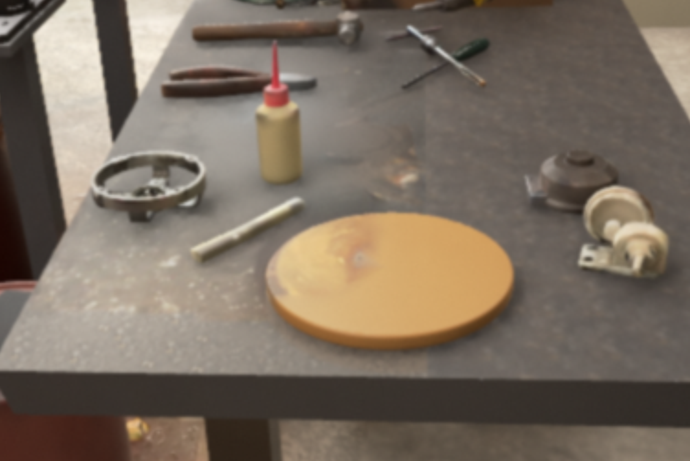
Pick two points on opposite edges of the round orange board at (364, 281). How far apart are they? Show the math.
Actual size ~ 19.6 cm
Edges: (266, 281), (513, 281)
Apparent size = 513 - 266 = 247 px
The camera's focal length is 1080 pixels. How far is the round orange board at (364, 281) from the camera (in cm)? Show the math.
Depth = focal length * actual size / apparent size = 1080 * 19.6 / 247 = 85.7 cm
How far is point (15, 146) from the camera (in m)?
1.33
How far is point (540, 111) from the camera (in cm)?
119.1
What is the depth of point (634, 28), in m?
1.42
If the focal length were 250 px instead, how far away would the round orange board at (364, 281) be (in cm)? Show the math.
Depth = focal length * actual size / apparent size = 250 * 19.6 / 247 = 19.8 cm
